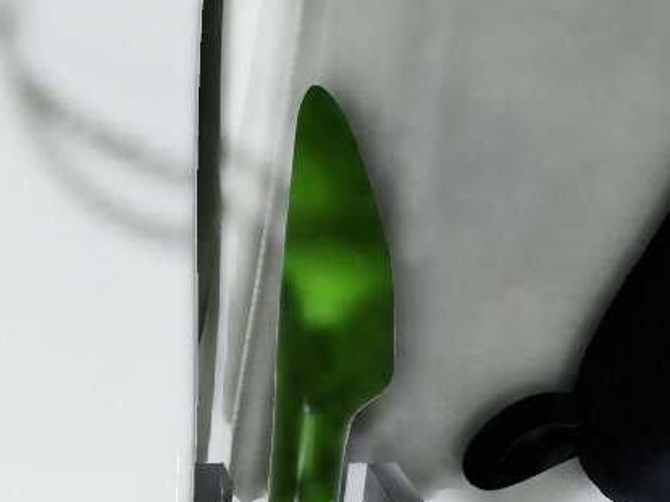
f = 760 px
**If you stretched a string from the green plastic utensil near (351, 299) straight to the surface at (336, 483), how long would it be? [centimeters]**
About 4.1cm, straight-line.

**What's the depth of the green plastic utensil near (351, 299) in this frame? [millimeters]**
That's 157mm.

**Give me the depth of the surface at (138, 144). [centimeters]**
Its depth is about 17.6cm.

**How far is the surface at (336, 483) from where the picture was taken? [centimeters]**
Close to 16.2cm.

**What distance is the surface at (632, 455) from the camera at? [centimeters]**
It's roughly 17.9cm from the lens.

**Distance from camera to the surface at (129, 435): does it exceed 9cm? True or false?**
true

